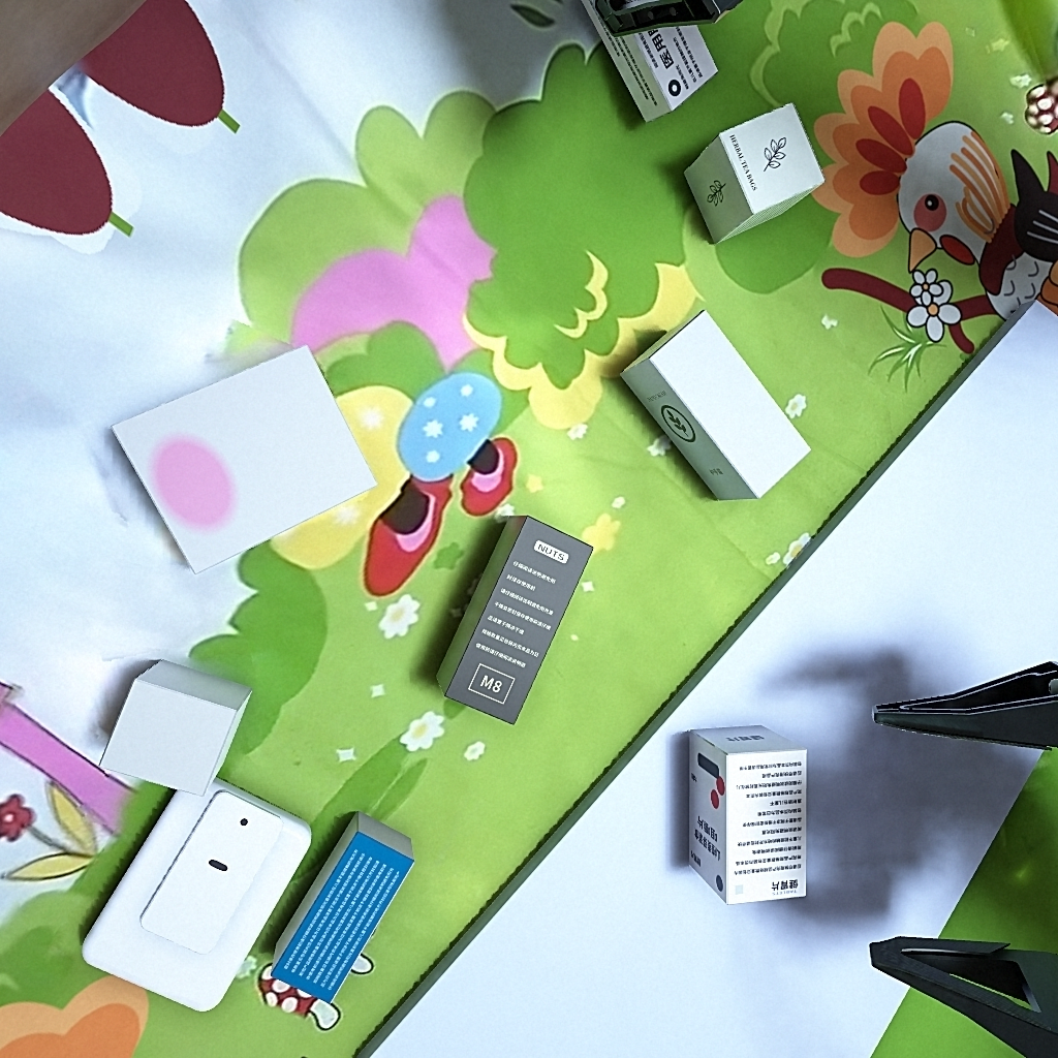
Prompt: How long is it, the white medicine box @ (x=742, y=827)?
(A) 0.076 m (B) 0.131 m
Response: (A)

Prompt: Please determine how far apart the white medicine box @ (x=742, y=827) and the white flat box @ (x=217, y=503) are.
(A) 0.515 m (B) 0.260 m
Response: (B)

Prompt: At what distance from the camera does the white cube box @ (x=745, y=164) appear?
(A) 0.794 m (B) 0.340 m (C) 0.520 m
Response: (B)

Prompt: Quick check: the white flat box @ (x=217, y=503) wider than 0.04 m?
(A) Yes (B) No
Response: (A)

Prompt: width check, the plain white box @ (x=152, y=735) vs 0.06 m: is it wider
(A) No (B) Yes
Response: (A)

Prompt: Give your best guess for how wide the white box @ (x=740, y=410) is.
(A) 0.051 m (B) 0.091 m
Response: (A)

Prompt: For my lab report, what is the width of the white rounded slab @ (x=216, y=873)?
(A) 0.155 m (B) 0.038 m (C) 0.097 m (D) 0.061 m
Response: (D)

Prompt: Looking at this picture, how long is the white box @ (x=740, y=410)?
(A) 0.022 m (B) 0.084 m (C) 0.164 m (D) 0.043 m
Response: (B)

